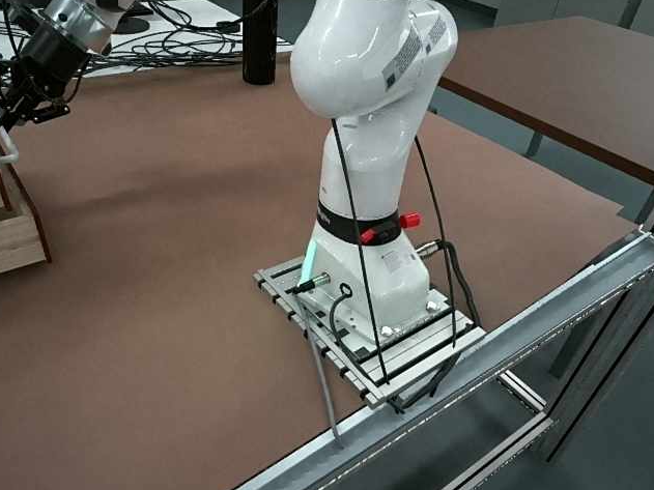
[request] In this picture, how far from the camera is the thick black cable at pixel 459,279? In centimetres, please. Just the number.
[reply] 80
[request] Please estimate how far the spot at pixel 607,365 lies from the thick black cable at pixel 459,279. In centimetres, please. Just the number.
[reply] 65
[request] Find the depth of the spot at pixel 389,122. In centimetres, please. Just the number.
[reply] 64
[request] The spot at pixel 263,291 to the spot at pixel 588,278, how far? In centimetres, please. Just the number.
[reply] 59
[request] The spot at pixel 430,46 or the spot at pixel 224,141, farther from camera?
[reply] spot at pixel 224,141
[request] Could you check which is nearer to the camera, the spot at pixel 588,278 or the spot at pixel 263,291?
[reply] spot at pixel 263,291
